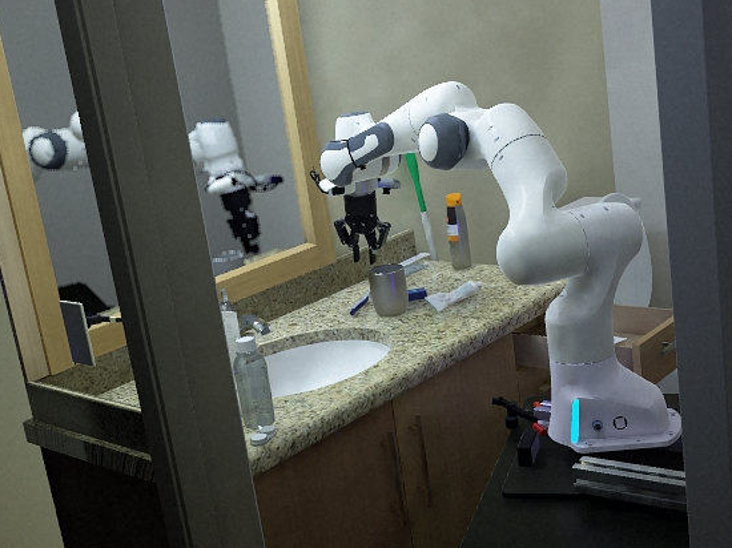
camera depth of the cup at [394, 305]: 2.40 m
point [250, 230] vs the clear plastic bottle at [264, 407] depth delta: 0.61 m
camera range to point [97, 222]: 2.17 m
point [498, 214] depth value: 3.22 m
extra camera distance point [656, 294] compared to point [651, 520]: 2.15 m
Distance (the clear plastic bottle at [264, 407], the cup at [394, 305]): 0.61 m
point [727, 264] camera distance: 0.89 m
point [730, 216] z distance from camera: 0.89 m
